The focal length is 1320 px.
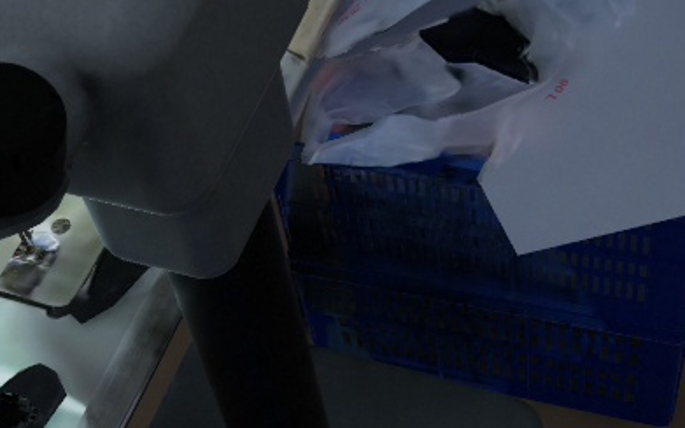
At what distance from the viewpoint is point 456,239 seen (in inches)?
80.20

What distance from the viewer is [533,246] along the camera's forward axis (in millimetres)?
1701

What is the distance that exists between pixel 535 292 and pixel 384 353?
39.2 centimetres

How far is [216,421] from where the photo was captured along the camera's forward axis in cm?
204.2

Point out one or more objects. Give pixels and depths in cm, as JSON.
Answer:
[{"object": "blue crate", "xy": [666, 367], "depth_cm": 210.2}]

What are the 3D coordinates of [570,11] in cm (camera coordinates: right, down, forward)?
(32.4, -28.9, 192.5)

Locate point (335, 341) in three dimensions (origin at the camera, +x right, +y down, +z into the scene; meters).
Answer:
(-0.013, 0.227, 2.357)

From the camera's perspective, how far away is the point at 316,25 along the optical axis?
1866 millimetres

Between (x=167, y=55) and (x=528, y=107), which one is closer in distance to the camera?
(x=167, y=55)

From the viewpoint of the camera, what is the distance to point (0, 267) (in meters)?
1.647

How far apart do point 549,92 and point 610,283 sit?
316 millimetres

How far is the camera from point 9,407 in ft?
4.387

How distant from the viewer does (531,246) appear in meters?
1.701

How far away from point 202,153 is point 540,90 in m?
0.885

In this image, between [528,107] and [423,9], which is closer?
[528,107]

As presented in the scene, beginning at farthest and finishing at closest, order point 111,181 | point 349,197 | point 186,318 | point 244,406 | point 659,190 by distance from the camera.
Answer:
point 349,197 > point 659,190 > point 244,406 > point 186,318 > point 111,181

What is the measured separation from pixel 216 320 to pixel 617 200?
0.588 m

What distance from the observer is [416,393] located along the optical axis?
6.667ft
